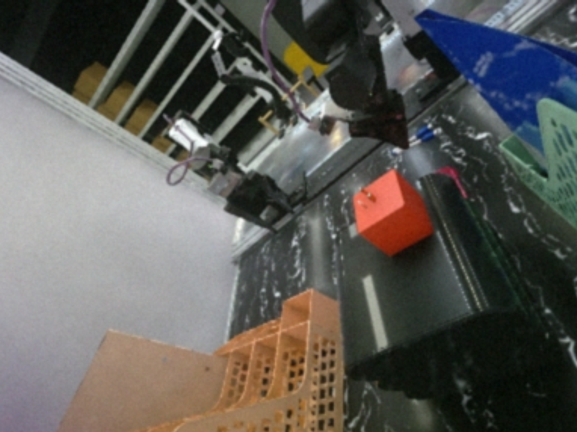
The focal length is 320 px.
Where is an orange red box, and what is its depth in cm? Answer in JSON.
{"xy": [407, 222], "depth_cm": 32.8}
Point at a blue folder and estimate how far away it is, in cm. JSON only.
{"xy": [502, 59], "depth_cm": 25.4}
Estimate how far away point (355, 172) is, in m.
0.87
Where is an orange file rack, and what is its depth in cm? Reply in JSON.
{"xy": [304, 316], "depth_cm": 66.3}
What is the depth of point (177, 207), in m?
1.15
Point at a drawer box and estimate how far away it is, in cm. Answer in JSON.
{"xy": [438, 299], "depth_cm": 29.8}
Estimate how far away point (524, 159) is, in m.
0.48
